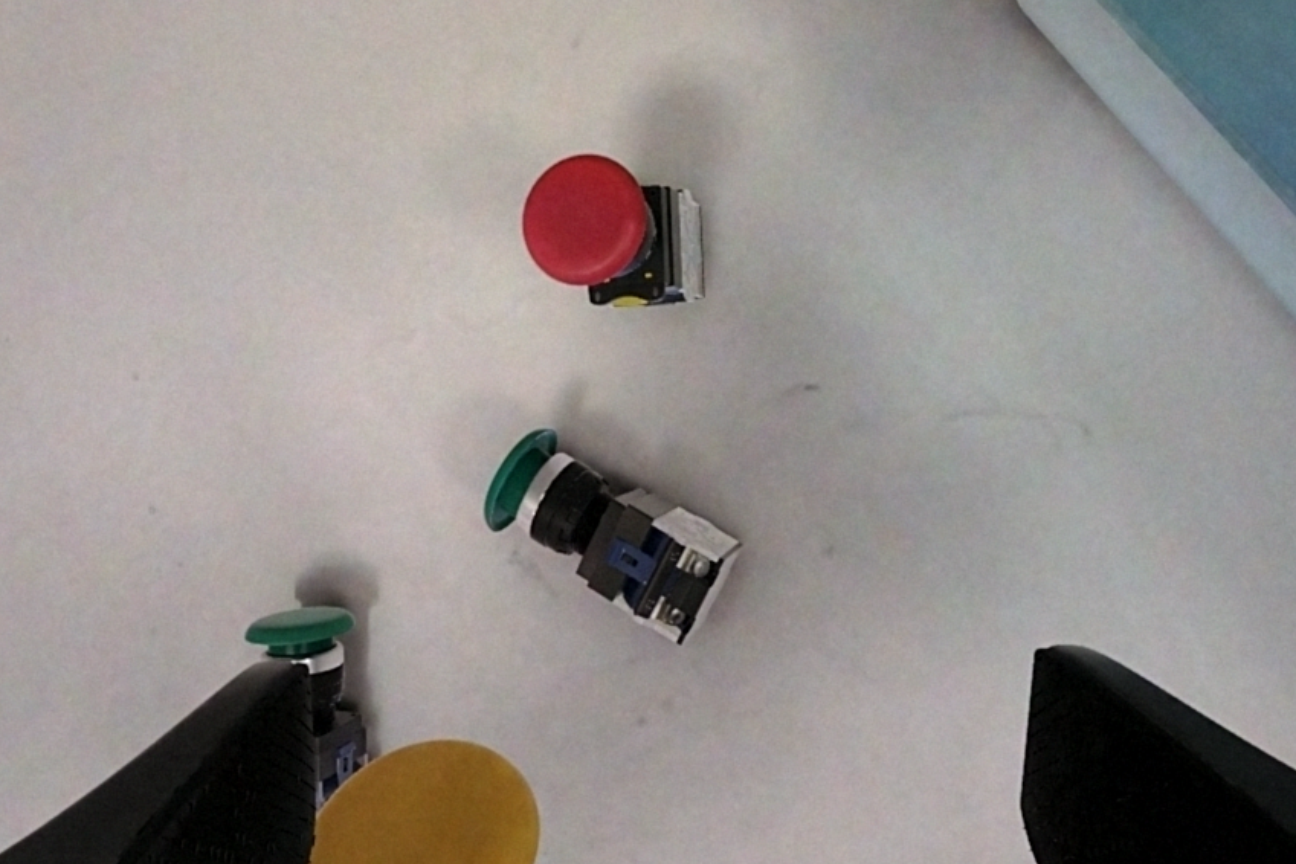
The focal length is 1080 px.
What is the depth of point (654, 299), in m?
0.335
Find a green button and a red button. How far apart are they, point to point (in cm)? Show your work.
Green button: at (648, 541), depth ≈ 33.4 cm
Red button: at (579, 225), depth ≈ 30.6 cm
Offset in the image plane ≈ 9.8 cm
Depth offset = 33.4 - 30.6 = 2.8 cm
Straight-line distance = √(offset in the image plane² + depth offset²) = √(9.8² + 2.8²) = 10.2 cm
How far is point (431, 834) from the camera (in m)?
0.161
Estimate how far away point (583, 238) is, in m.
0.305
